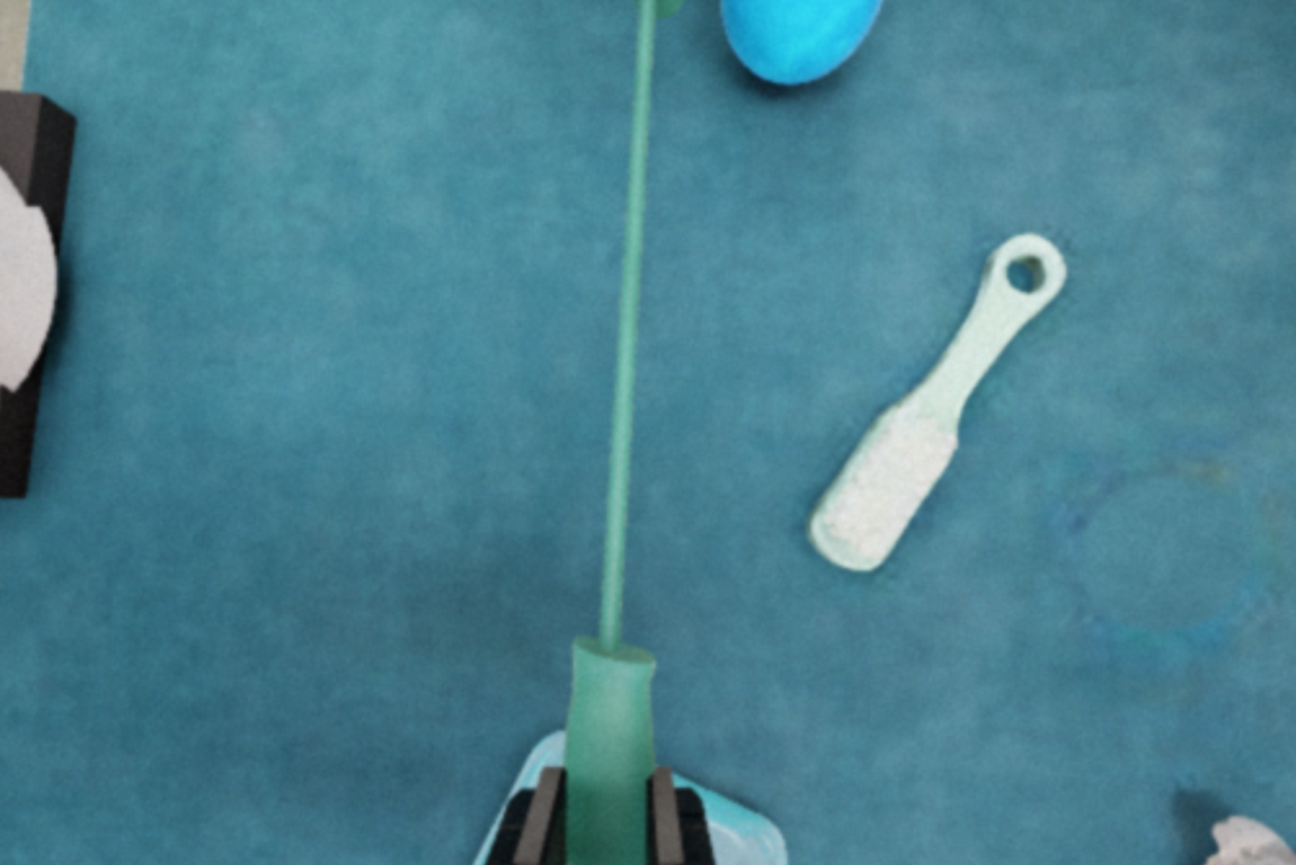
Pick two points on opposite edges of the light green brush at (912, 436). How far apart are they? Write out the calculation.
Actual size ≈ 16.3 cm
Edges: (831, 559), (1044, 240)
Size in the image = √((1044 − 831)² + (559 − 240)²) = 384 px
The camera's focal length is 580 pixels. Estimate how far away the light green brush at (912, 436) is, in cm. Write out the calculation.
Depth = focal length × actual size / size in the image = 580 × 16.3 / 384 = 24.6 cm
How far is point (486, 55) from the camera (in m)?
0.259
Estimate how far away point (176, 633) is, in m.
0.248
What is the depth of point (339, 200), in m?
0.256
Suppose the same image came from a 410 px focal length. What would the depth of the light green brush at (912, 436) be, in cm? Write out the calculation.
Depth = focal length × actual size / size in the image = 410 × 16.3 / 384 = 17.4 cm
